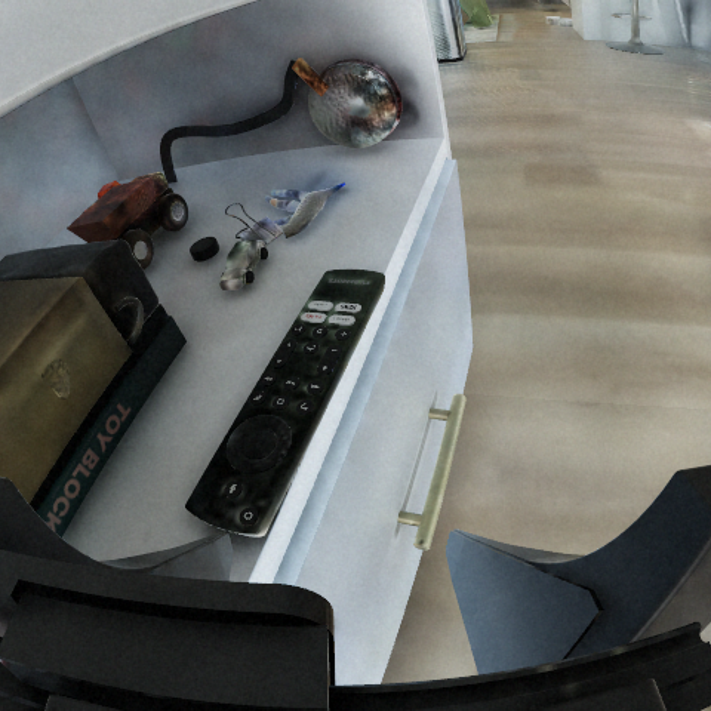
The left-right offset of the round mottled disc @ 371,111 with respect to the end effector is 33 mm to the right.
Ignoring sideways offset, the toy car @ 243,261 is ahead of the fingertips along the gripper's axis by 193 mm.
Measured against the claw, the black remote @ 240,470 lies left.
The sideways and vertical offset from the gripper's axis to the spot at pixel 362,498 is 13 mm to the right and 60 mm down.
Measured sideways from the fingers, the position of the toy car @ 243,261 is 60 mm to the left.
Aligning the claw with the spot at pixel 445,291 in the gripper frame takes 96 mm to the right and 18 mm down.
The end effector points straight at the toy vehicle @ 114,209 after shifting 169 mm to the left and 71 mm up.
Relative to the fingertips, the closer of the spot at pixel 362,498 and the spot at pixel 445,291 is the spot at pixel 362,498.
